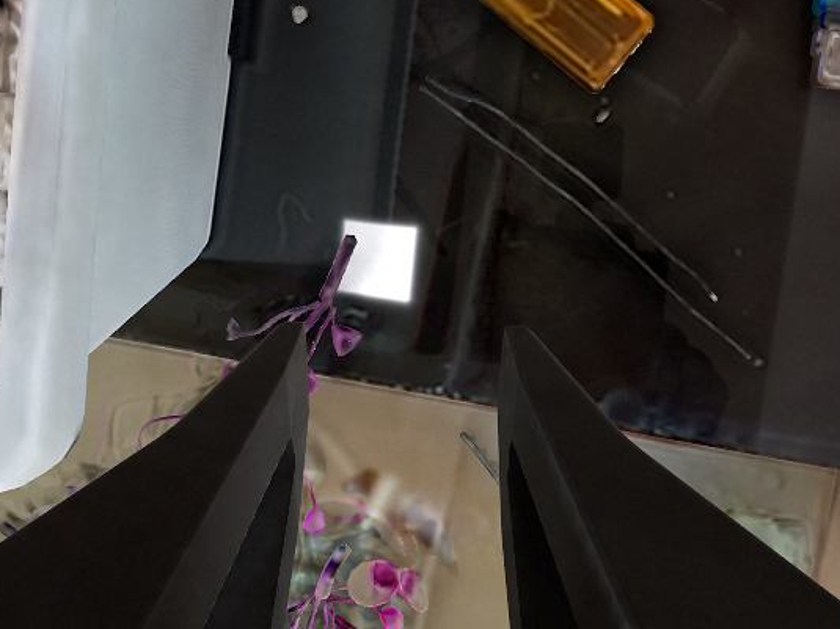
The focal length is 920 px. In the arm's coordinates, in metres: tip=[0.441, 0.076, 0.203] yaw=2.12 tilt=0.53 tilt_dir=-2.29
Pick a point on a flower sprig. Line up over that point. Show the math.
Flower sprig: at (366, 592)
Where the gripper would land: (496, 256)
Offset right in the picture ≈ -0.028 m
Offset up in the picture ≈ -0.084 m
Picture right, in the arm's axes = (cos(yaw), sin(yaw)) = (cos(2.12), sin(2.12)) = (-0.522, 0.853)
Picture up, in the arm's axes = (-sin(yaw), cos(yaw)) = (-0.853, -0.522)
Move = offset right × picture right + offset up × picture up = -0.028 × (-0.522, 0.853) + (-0.084) × (-0.853, -0.522) = (0.086, 0.020) m
Target = tip + move = (0.441, 0.076) + (0.086, 0.020) = (0.527, 0.096) m
Length of the move = √(0.086² + 0.020²) = 0.088 m
Lined up before moving (within 0.02 m)? 0.088 ≥ 0.02, so no
